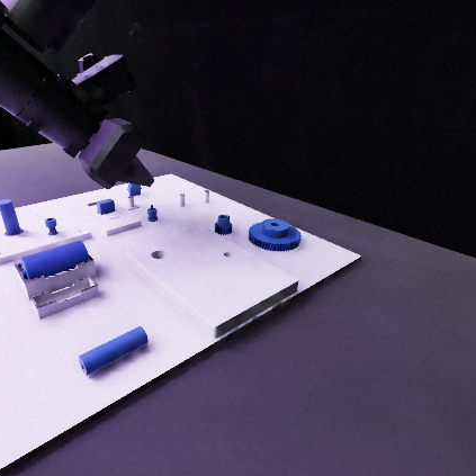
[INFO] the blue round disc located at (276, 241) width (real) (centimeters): 6.3
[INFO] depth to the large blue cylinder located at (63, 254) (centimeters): 32.2
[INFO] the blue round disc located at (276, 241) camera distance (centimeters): 38.9
